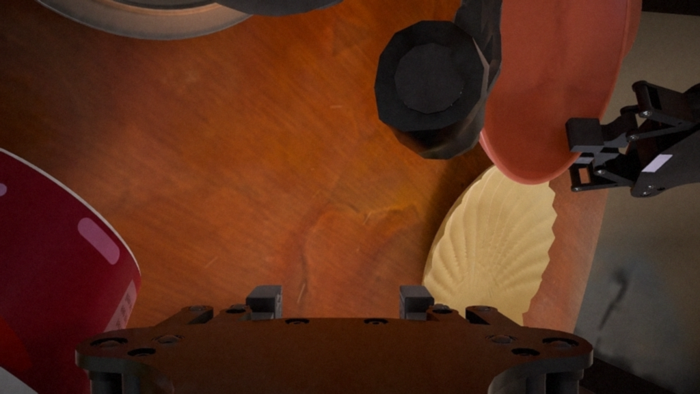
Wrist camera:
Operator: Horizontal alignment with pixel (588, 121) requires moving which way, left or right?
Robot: It's right for pixel (588, 121).
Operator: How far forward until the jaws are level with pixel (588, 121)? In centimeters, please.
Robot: 18.8 centimeters in the pointing direction.
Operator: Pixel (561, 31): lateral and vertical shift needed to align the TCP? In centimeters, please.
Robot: Roughly 12.2 centimeters to the right and 11.8 centimeters up.
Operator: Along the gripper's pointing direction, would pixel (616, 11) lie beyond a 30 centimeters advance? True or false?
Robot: False.
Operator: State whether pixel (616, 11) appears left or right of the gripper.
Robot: Pixel (616, 11)? right.
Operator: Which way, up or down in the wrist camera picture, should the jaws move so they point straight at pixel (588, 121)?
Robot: That's a move up.
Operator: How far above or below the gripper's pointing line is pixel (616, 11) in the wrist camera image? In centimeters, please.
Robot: That's 13.0 centimeters up, gripper frame.
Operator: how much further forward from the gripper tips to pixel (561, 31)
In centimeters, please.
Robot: 19.3 centimeters more.
